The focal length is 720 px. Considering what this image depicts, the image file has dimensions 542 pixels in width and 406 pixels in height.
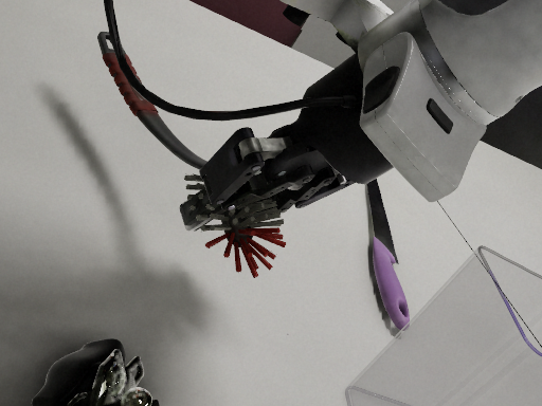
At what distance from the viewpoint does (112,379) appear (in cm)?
40.2

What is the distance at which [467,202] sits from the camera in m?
1.137

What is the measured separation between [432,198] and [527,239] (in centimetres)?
87.0

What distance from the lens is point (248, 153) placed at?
1.432 feet

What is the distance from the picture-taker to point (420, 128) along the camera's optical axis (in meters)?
0.373

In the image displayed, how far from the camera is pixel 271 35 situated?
1765mm

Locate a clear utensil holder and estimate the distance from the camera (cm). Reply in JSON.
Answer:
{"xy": [512, 323], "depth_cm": 45.3}

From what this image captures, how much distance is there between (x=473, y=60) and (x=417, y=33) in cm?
3.5

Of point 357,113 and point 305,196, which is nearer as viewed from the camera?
point 357,113

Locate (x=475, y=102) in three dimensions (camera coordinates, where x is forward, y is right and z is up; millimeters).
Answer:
(395, 114, 56)

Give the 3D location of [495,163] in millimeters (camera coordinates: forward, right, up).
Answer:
(1438, 454, 80)

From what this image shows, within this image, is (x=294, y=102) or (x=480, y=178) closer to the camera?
(x=294, y=102)

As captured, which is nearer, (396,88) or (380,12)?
(396,88)

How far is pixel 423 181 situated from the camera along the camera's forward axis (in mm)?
379

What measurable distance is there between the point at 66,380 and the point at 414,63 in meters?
0.256

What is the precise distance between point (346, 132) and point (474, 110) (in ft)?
0.251

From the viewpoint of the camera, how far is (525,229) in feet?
4.000

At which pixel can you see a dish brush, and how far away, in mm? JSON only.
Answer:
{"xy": [245, 219], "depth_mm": 528}

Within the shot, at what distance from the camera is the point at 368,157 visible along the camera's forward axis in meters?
0.439
